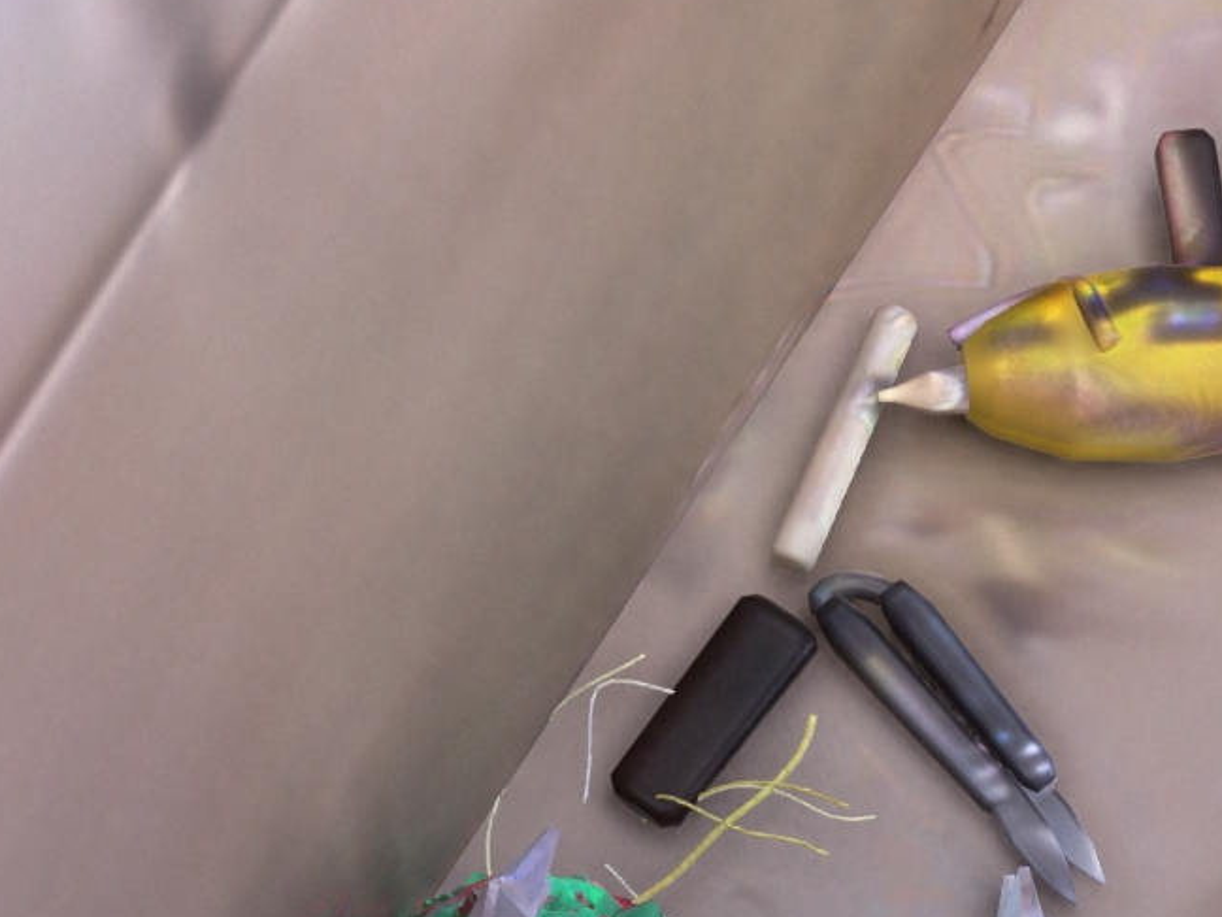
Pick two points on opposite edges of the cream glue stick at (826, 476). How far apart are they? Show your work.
Actual size ≈ 7.2 cm
Edges: (786, 569), (900, 307)
Size in the image = √((900 − 786)² + (569 − 307)²) = 286 px
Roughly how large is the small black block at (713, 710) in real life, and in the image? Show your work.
Actual size ≈ 6.1 cm
Edges: (636, 814), (788, 613)
Size in the image = √((788 − 636)² + (814 − 613)²) = 252 px
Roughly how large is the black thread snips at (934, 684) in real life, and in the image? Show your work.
Actual size ≈ 9.4 cm
Edges: (832, 573), (1099, 864)
Size in the image = √((1099 − 832)² + (864 − 573)²) = 395 px
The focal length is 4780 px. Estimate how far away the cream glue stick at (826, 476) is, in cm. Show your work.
Depth = focal length × actual size ÷ size in the image = 4780 × 7.2 ÷ 286 = 120.3 cm
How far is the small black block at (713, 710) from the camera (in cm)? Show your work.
Depth = focal length × actual size ÷ size in the image = 4780 × 6.1 ÷ 252 = 115.7 cm
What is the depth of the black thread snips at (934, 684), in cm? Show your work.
Depth = focal length × actual size ÷ size in the image = 4780 × 9.4 ÷ 395 = 113.8 cm
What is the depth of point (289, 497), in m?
0.852
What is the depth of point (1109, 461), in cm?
116.3
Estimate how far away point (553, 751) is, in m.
1.142
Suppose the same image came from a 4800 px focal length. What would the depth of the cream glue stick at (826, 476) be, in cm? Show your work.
Depth = focal length × actual size ÷ size in the image = 4800 × 7.2 ÷ 286 = 120.8 cm
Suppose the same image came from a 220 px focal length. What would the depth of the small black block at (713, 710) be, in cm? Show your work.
Depth = focal length × actual size ÷ size in the image = 220 × 6.1 ÷ 252 = 5.3 cm
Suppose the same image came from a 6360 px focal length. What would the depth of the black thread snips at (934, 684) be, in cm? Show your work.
Depth = focal length × actual size ÷ size in the image = 6360 × 9.4 ÷ 395 = 151.4 cm
